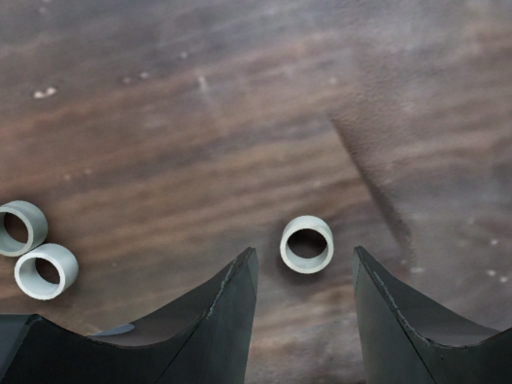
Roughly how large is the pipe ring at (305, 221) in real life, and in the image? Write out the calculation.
Real size ~ 2.3 cm
Edge pixels: (306, 215), (306, 273)
Apparent size = 273 - 215 = 58 px
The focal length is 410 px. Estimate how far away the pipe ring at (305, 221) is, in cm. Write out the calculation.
Depth = focal length * real size / apparent size = 410 * 2.3 / 58 = 16.3 cm
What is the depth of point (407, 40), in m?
0.155
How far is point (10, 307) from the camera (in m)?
0.185
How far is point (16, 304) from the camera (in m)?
0.185
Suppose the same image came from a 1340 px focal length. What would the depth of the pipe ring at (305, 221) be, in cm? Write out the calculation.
Depth = focal length * real size / apparent size = 1340 * 2.3 / 58 = 53.1 cm
